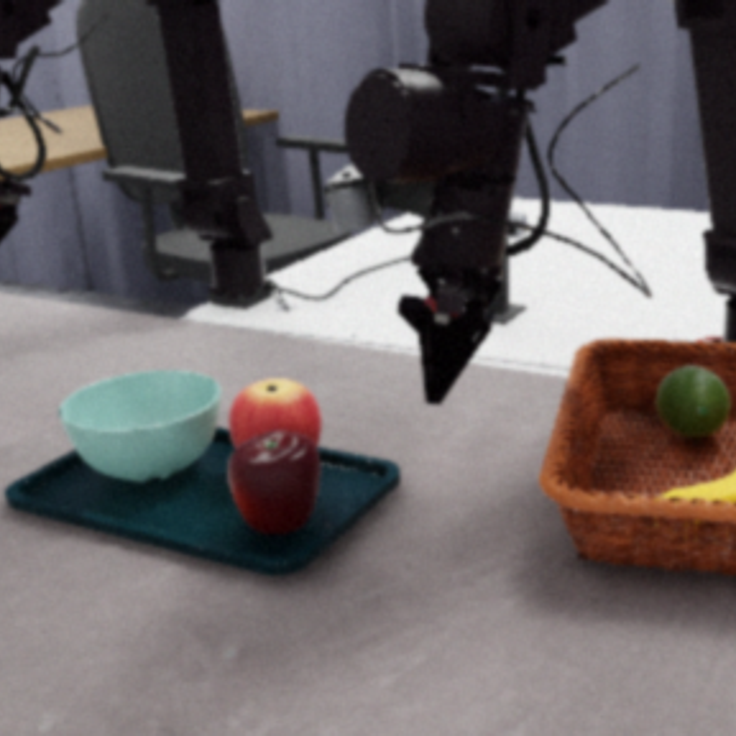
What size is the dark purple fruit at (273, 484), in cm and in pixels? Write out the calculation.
True span ≈ 6.9 cm
Opposite edges: (273, 432), (273, 534)
Apparent span = 534 - 432 = 102 px
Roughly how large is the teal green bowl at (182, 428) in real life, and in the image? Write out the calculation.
True span ≈ 10.8 cm
Opposite edges: (64, 425), (217, 425)
Apparent span = 217 - 64 = 153 px
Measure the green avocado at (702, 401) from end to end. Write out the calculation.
True span ≈ 5.6 cm
Opposite edges: (657, 401), (730, 401)
Apparent span = 730 - 657 = 73 px
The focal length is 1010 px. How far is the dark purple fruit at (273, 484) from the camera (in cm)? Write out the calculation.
Distance = focal length × true span / apparent span = 1010 × 6.9 / 102 = 68.3 cm
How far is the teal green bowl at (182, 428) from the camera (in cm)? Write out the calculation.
Distance = focal length × true span / apparent span = 1010 × 10.8 / 153 = 71.3 cm
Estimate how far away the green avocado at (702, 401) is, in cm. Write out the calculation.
Distance = focal length × true span / apparent span = 1010 × 5.6 / 73 = 77.5 cm
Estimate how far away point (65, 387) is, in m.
0.976
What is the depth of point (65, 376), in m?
1.002
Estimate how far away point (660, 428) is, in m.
0.846
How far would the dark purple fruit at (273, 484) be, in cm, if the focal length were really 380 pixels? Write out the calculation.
Distance = focal length × true span / apparent span = 380 × 6.9 / 102 = 25.7 cm
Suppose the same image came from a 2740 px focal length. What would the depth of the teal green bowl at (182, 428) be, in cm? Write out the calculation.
Distance = focal length × true span / apparent span = 2740 × 10.8 / 153 = 193.4 cm
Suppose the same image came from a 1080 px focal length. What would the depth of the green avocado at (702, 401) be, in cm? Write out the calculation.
Distance = focal length × true span / apparent span = 1080 × 5.6 / 73 = 82.8 cm
